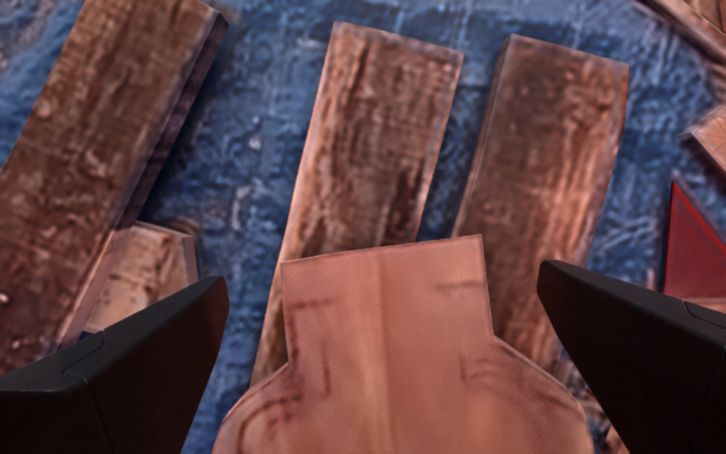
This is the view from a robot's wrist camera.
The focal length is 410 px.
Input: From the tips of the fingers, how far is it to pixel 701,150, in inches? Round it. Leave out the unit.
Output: 6
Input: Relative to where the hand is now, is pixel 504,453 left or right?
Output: right
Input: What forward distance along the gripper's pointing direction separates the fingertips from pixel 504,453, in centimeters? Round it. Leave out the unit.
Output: 1
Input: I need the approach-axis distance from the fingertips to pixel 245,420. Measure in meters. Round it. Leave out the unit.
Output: 0.02
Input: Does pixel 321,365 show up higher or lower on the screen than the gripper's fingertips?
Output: Lower
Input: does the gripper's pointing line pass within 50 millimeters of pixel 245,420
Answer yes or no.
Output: No
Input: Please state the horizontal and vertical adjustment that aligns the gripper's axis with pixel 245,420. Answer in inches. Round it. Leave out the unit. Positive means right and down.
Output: [-2, 3]
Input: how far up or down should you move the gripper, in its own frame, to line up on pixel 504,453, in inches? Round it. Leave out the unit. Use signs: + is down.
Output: 3
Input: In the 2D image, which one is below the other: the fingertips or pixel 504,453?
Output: Pixel 504,453
